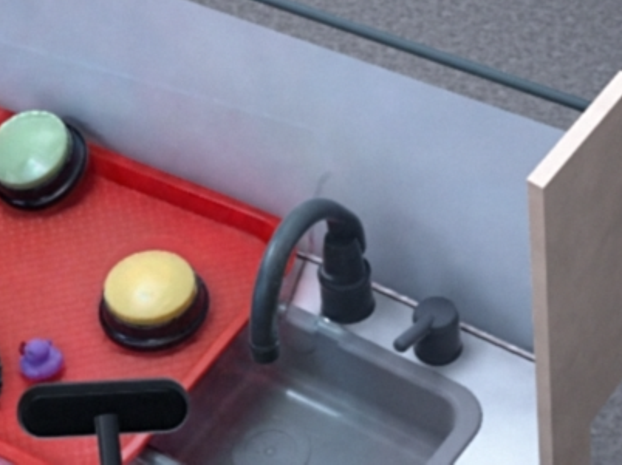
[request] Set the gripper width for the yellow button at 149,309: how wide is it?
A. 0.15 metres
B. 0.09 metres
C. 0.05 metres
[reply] B.
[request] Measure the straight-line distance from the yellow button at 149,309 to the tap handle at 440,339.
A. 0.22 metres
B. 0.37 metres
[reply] A.
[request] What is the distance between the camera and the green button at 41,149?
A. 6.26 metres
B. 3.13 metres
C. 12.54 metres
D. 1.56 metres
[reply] D.
